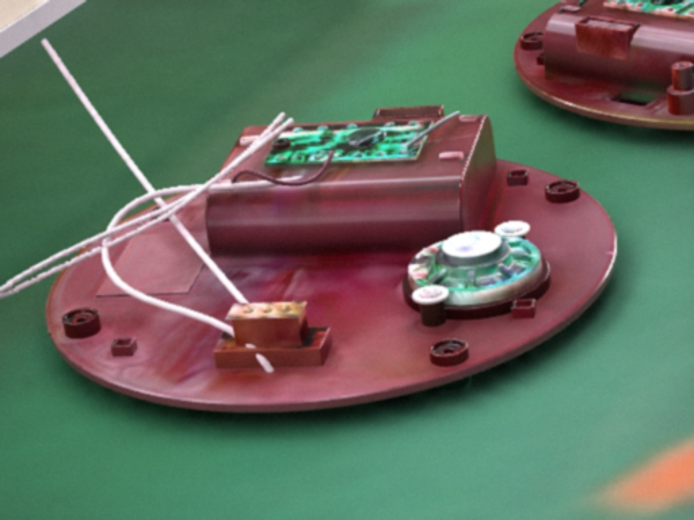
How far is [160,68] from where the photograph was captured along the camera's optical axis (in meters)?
0.682

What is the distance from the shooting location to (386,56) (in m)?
0.666

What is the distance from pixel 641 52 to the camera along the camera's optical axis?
0.591m

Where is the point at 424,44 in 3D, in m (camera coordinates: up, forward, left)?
(0.060, 0.671, -0.022)

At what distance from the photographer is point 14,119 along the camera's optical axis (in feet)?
2.165

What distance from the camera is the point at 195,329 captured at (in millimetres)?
509

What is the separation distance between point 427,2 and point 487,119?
0.154 metres

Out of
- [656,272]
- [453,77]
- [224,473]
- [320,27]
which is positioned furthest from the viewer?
[320,27]

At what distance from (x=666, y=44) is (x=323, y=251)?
11.3 cm

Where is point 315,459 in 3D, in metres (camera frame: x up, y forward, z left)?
(-0.039, 0.465, 0.006)

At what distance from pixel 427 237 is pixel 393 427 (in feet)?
0.211

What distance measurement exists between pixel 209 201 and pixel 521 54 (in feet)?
0.432

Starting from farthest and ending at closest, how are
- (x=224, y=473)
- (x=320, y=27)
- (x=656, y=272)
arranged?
(x=320, y=27) → (x=656, y=272) → (x=224, y=473)

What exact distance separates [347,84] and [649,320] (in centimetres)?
17.3

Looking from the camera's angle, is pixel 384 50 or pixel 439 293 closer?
pixel 439 293

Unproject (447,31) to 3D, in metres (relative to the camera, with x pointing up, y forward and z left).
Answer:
(0.064, 0.678, -0.028)

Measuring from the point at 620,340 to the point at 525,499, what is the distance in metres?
0.063

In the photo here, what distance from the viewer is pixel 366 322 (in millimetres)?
501

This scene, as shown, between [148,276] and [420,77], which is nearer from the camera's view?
[148,276]

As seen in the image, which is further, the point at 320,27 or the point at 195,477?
the point at 320,27

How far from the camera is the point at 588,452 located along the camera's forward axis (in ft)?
1.488

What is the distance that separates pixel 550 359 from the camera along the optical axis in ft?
1.607

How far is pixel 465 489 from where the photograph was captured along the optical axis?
1.468 ft
